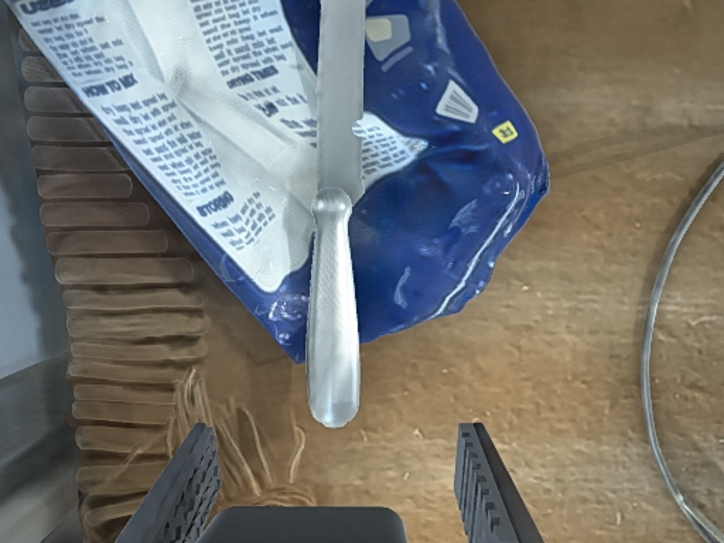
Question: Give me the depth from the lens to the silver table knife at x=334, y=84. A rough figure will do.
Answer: 18 centimetres

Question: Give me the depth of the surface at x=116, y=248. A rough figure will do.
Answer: 21 centimetres

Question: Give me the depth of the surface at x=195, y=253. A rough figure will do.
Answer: 21 centimetres

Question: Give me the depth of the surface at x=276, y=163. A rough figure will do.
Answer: 19 centimetres

